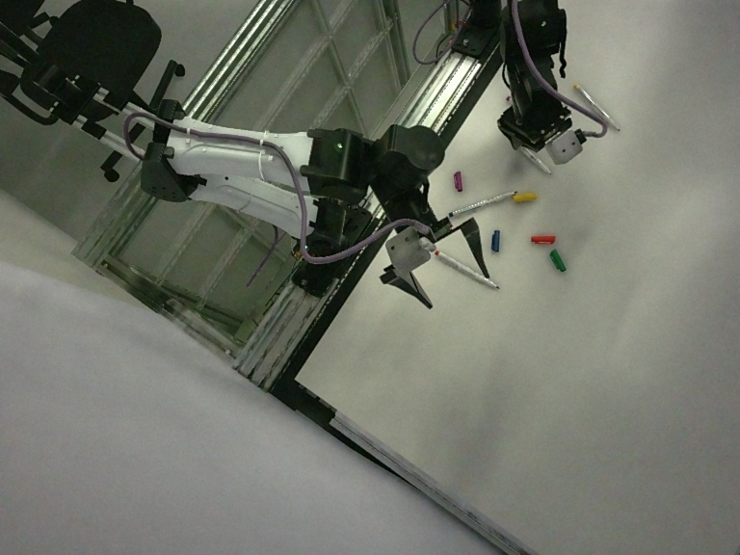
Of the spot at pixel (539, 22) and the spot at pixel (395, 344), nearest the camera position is the spot at pixel (539, 22).
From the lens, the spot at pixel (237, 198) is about 70.6 centimeters away.
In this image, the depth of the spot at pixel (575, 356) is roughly 79.0 centimeters.
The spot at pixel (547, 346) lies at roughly 80.5 centimeters from the camera.
